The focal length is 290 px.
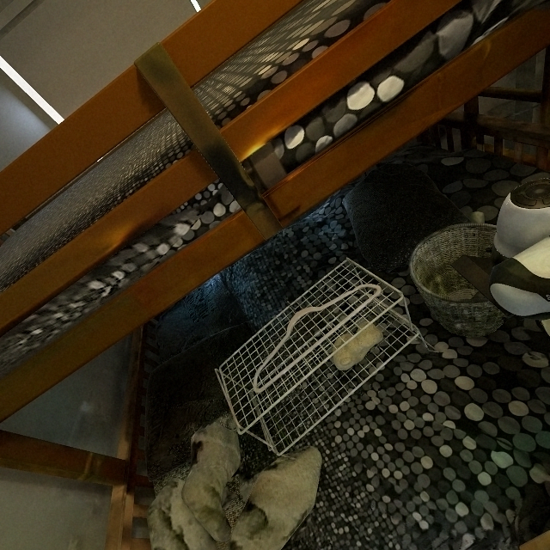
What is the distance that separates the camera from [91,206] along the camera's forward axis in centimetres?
67.5

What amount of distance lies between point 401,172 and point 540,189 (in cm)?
103.5

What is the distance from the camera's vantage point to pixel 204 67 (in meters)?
0.469

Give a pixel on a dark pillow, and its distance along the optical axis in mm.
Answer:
(375, 203), 1325 mm

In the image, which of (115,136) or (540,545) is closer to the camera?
(115,136)

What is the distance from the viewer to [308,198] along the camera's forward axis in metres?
0.662

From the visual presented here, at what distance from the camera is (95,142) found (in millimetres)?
484

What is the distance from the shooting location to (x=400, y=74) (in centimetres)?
57.3

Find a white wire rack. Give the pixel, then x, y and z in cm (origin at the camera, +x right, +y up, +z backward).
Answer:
(401, 320), at (40.1, -14.3, -90.6)

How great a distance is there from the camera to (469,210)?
47.05 inches

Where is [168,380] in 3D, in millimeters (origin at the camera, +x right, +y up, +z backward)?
(-471, -463, -1258)

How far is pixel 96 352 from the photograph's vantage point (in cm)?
74.3

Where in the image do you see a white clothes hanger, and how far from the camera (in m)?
(379, 289), 0.778 m

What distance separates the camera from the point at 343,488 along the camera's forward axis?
0.849 metres

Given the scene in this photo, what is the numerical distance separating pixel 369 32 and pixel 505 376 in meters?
0.918

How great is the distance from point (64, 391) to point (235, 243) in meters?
1.153

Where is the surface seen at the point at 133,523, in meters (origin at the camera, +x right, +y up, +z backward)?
(-0.578, -1.018, -1.170)

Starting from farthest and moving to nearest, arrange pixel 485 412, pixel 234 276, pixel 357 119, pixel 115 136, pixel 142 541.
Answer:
pixel 234 276 > pixel 142 541 > pixel 485 412 > pixel 357 119 > pixel 115 136

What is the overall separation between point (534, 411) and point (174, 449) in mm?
1155

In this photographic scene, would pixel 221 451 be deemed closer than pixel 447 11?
No
